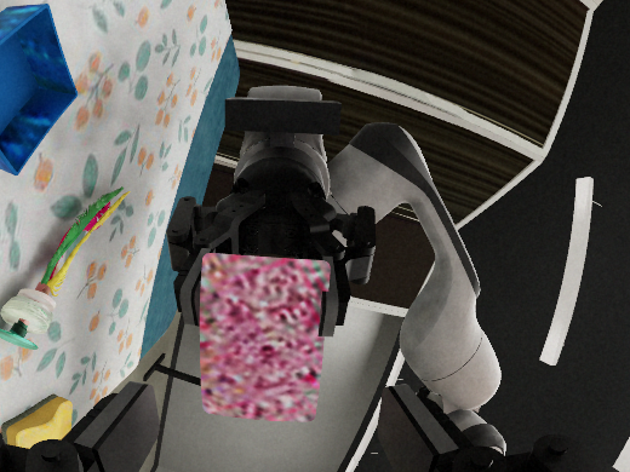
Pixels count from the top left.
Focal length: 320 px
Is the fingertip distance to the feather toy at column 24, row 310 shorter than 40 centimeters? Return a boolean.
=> True
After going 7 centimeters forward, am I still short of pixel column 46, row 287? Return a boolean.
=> True
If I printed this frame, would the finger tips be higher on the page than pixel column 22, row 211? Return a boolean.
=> False
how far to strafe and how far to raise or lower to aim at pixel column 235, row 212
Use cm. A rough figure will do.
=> left: 2, up: 6
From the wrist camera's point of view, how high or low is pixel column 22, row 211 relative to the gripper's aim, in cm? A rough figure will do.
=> up: 6
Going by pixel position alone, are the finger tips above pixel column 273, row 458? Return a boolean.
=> True
